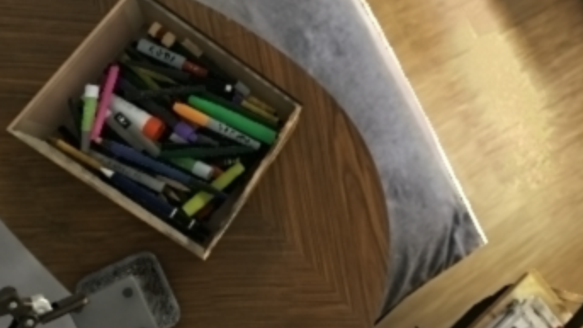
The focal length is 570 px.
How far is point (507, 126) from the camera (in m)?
1.924
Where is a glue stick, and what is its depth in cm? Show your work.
Location: (133, 113)
Endpoints: (110, 100), (161, 133)
Apparent span = sqrt((161 - 110)^2 + (133 - 100)^2) = 61 px
True span: about 6.7 cm
Distance from the camera = focal length * true span / apparent span = 570 * 6.7 / 61 = 62.6 cm
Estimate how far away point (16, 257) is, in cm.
99.1
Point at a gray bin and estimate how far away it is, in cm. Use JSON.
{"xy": [128, 313], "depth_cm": 58.0}
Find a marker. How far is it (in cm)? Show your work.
Location: (198, 114)
Endpoints: (174, 105), (258, 147)
Apparent span = sqrt((258 - 174)^2 + (147 - 105)^2) = 94 px
True span: about 10.6 cm
Distance from the camera = focal length * true span / apparent span = 570 * 10.6 / 94 = 64.3 cm
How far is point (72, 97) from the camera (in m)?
0.656
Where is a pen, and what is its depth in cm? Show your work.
Location: (111, 145)
Endpoints: (96, 139), (227, 196)
Apparent span = sqrt((227 - 96)^2 + (196 - 139)^2) = 143 px
True span: about 15.5 cm
Distance from the camera = focal length * true span / apparent span = 570 * 15.5 / 143 = 61.8 cm
